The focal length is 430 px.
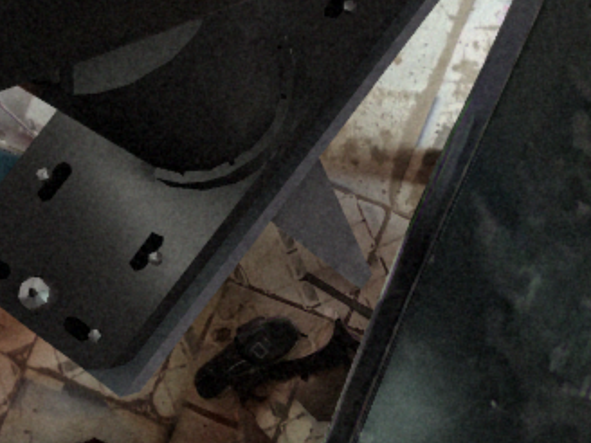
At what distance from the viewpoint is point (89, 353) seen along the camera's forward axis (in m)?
0.160

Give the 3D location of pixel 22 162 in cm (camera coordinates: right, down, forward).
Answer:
(-8.7, -1.6, 17.9)

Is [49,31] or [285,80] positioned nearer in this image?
[49,31]

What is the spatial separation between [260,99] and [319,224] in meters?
0.184

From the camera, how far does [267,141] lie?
151 millimetres

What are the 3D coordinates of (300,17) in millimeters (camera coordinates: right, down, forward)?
(7, -68, 168)

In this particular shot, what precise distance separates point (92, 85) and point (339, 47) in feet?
0.281

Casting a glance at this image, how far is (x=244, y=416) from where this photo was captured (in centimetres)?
93.7

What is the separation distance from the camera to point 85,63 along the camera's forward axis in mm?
110

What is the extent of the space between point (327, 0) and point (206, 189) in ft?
0.257

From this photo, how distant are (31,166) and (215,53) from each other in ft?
0.319

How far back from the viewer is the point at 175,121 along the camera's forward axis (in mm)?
124

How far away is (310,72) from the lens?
0.163 m

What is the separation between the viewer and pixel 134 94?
0.361ft

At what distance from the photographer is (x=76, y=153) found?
0.175 meters
